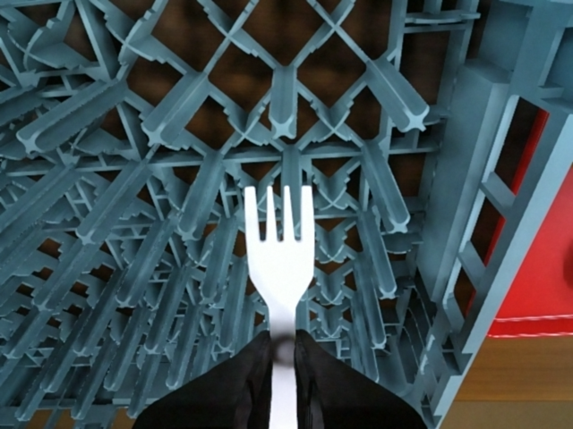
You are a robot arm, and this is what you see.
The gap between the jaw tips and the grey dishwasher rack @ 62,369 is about 24.7 cm.
